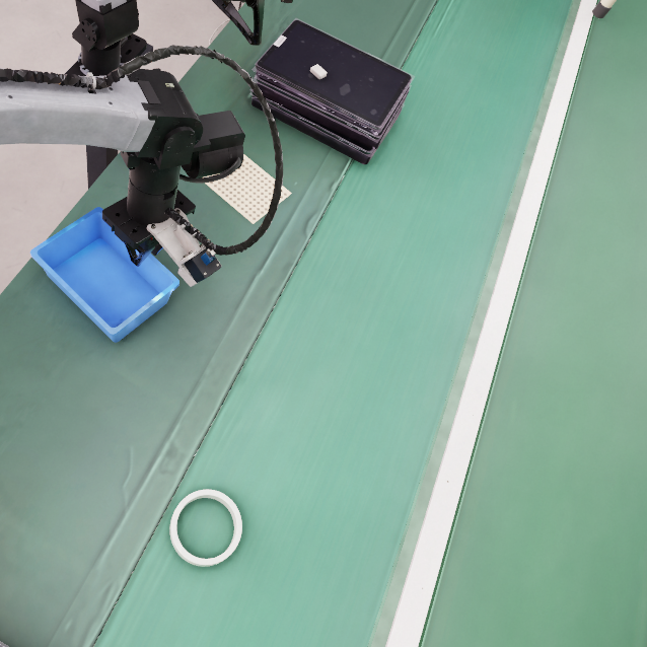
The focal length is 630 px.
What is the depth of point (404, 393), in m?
0.923
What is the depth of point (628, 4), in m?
1.580
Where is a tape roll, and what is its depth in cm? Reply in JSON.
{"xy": [174, 518], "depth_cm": 75.6}
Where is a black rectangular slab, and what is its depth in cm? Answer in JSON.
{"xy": [366, 98], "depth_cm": 107.4}
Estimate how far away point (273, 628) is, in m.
0.739
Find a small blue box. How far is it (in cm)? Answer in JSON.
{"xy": [73, 266], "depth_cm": 91.6}
